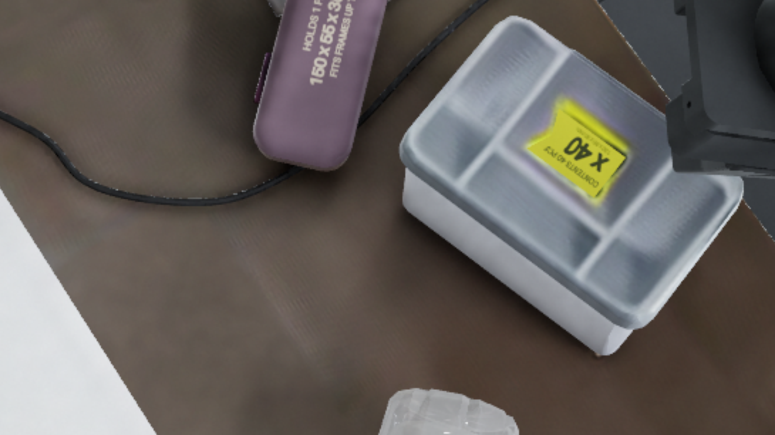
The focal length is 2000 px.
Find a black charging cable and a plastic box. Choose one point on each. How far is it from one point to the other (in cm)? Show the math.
Black charging cable: pixel (297, 168), depth ≈ 98.9 cm
Plastic box: pixel (569, 218), depth ≈ 90.5 cm
Difference in the image plane ≈ 12.8 cm
Depth difference = 98.9 - 90.5 = 8.4 cm
Distance = sqrt(difference in the image plane^2 + depth difference^2) = sqrt(12.8^2 + 8.4^2) = 15.3 cm
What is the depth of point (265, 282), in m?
0.974
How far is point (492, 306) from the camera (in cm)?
97.7
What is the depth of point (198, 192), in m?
0.987
